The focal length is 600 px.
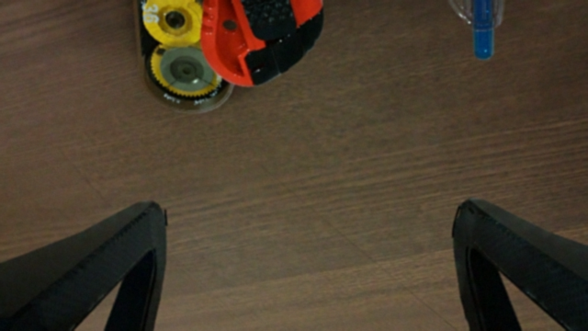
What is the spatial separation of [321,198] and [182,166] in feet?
0.294

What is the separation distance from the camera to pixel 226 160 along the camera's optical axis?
36.1cm

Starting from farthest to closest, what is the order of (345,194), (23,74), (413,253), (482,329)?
(413,253)
(345,194)
(23,74)
(482,329)

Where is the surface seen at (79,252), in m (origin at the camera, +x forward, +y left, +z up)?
(0.104, 0.037, -0.015)

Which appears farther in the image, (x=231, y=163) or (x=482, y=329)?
(x=231, y=163)

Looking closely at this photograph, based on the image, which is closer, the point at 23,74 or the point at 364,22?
the point at 364,22

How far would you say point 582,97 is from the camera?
32.6 centimetres

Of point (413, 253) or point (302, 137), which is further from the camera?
point (413, 253)

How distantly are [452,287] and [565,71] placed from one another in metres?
0.199

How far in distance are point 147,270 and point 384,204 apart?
26.4 centimetres

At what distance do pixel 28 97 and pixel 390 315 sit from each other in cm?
31.3

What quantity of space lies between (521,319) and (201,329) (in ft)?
0.854

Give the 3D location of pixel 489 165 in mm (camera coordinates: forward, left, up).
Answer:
(362, -118, 0)

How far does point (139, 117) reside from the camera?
1.107 ft

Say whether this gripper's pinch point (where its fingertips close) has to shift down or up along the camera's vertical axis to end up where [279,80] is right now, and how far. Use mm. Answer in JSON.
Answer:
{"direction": "up", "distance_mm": 60}

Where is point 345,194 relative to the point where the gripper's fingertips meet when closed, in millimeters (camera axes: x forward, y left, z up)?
(227, -29, -4)

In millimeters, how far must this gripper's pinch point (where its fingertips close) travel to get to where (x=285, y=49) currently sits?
51

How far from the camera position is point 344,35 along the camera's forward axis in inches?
11.78

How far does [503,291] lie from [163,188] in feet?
0.900

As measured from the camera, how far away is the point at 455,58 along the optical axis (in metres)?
0.308

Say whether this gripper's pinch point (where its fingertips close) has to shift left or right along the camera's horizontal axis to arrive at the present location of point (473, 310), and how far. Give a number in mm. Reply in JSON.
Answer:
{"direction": "right", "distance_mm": 37}

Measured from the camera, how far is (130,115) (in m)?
0.337

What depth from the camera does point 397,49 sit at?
30.5 centimetres

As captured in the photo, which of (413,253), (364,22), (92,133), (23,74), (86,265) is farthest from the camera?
(413,253)

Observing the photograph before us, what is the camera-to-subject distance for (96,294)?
0.104 metres

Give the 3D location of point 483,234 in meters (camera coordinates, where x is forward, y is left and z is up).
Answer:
(0.132, -0.042, -0.015)

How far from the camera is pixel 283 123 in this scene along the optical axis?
0.340 meters
